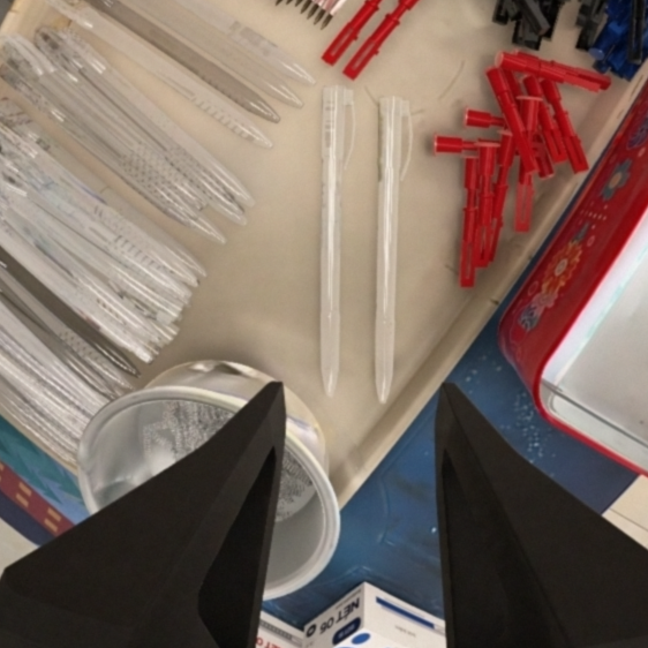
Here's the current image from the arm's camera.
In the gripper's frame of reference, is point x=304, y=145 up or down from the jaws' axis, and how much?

Up by 23 millimeters

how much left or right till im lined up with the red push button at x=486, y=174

Right by 48 millimeters

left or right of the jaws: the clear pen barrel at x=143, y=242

Left

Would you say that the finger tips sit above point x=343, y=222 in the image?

No

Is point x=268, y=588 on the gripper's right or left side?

Left

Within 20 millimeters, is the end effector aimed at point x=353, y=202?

Yes

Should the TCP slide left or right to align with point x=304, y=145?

Left

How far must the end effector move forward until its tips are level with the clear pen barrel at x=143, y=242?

Around 100 millimeters

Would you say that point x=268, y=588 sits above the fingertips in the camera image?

No

